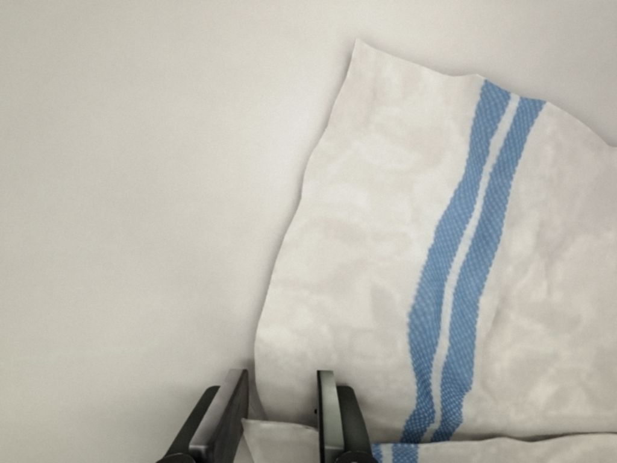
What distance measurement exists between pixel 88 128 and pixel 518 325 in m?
0.197

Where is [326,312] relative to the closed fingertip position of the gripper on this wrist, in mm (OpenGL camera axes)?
(17, 31, 2)

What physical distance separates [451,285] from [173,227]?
11.7 cm

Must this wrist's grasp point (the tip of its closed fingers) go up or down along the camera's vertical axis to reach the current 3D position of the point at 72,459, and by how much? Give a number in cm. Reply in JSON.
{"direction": "down", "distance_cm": 4.0}

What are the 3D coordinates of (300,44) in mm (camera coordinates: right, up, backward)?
(-4, 80, -109)

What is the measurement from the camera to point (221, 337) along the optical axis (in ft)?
0.375

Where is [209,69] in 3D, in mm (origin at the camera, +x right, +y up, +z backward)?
(-43, 70, -109)

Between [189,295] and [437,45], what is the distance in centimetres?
15.5

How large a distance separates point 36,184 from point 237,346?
0.112 metres

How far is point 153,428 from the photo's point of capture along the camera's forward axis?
0.116 meters

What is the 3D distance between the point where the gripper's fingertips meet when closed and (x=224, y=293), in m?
0.046

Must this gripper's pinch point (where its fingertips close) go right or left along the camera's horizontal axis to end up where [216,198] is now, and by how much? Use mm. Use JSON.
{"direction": "left", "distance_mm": 30}

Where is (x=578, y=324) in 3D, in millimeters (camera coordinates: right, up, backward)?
(110, -38, -104)

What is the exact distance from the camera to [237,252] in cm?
11.3

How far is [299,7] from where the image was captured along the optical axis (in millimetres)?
109

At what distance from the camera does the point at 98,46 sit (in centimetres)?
10.8

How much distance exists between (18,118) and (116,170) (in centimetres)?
4.6

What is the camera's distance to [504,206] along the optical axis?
10.0cm

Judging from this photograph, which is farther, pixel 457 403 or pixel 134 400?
pixel 134 400

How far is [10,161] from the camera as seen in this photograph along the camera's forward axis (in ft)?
0.358

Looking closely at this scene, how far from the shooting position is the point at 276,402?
101 millimetres

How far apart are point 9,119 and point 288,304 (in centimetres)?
14.2

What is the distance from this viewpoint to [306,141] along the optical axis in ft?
0.365
